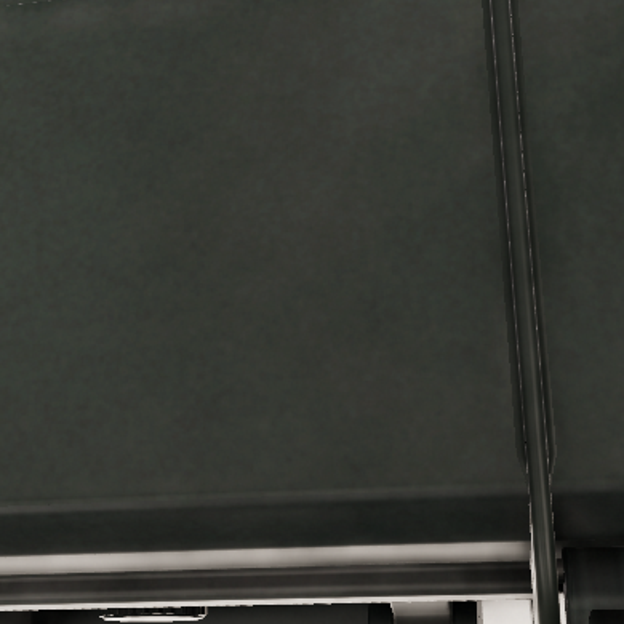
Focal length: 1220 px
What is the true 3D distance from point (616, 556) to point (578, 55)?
0.074 m
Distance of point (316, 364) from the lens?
0.177 m
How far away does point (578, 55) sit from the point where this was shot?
0.183 m
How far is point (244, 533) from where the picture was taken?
0.176 m
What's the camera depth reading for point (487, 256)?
0.177 m
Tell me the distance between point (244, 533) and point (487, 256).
0.053 m
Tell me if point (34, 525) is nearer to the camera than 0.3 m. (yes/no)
Yes
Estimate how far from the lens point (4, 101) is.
0.198 m
